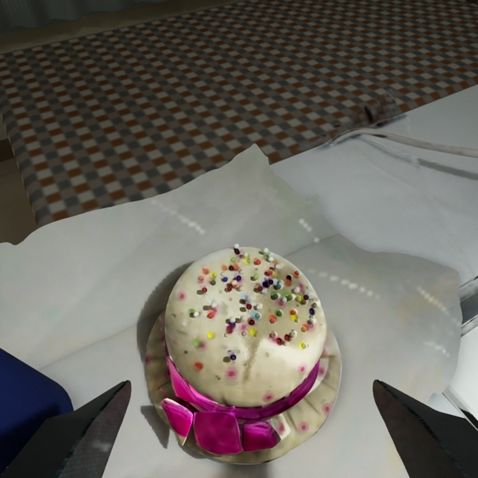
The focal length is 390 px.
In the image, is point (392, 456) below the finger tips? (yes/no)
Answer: Yes.
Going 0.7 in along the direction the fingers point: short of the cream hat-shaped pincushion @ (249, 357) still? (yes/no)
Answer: Yes.
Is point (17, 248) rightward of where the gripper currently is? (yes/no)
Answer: No.
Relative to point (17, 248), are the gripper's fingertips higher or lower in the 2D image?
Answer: Lower.
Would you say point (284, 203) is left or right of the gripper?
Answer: Right.
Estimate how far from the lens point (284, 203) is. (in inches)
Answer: 13.1 in.
